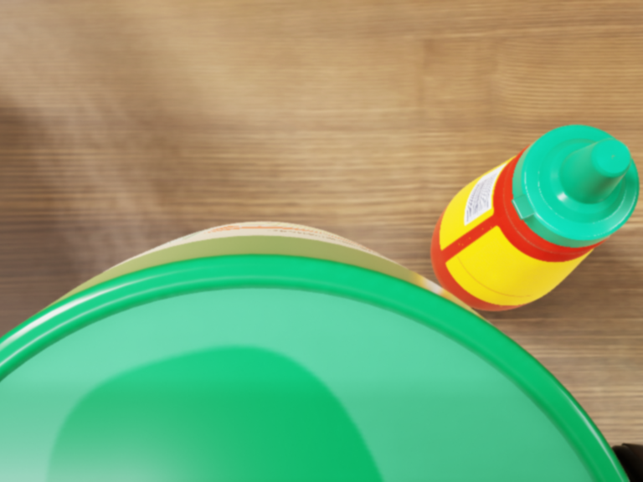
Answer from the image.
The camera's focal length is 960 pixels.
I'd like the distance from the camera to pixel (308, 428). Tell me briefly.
The camera is 74 millimeters from pixel (308, 428).

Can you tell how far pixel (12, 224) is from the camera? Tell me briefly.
About 474 millimeters.

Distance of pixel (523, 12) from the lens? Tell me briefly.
Depth: 513 millimeters.

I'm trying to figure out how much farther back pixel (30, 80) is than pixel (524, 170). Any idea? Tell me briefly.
155 millimeters, approximately.

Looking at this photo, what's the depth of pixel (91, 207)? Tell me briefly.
It's about 479 millimeters away.

